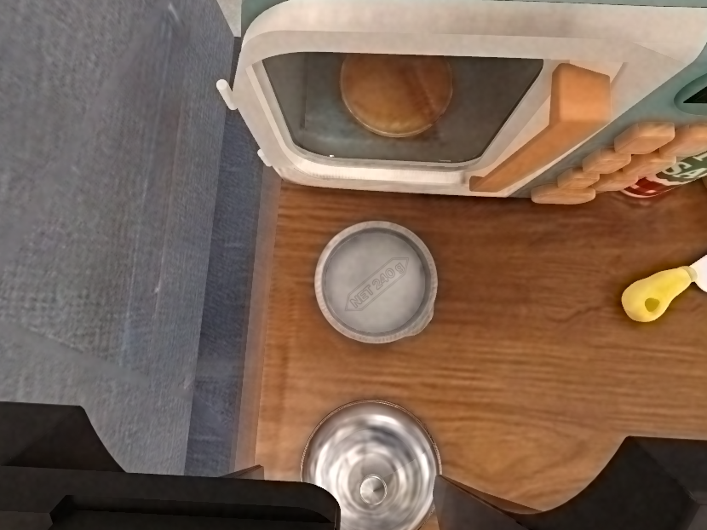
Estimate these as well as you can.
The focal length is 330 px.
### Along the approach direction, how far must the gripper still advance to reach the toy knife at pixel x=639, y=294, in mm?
100 mm.

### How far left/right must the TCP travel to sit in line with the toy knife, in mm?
189 mm to the right.

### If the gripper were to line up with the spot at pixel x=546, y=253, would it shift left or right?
Right.

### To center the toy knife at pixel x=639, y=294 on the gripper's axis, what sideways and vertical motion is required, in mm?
189 mm to the right; 47 mm up.

